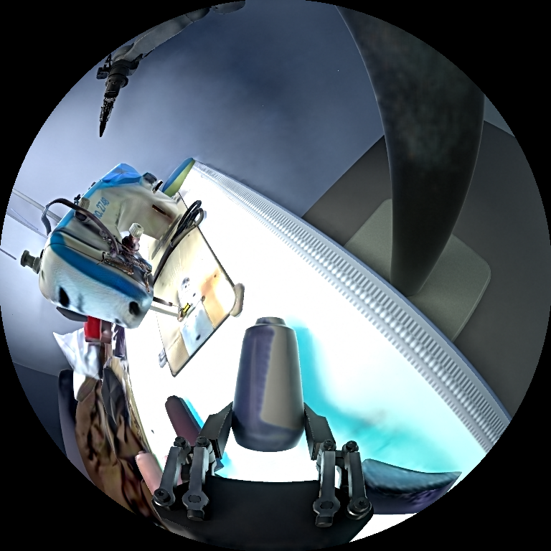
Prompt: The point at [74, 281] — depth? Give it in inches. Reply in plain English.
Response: It's about 4.6 in away.

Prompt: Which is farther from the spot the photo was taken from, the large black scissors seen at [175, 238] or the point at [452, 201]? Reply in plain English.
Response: The large black scissors seen at [175, 238], I'd say.

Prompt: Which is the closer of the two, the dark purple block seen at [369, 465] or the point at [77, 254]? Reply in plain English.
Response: the dark purple block seen at [369, 465]

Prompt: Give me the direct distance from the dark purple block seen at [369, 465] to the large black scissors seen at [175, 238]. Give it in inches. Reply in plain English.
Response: They're about 18.4 in apart.

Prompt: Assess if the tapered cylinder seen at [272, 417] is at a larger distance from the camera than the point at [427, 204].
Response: No

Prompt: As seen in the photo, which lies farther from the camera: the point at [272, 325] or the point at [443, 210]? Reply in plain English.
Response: The more distant is the point at [443, 210].

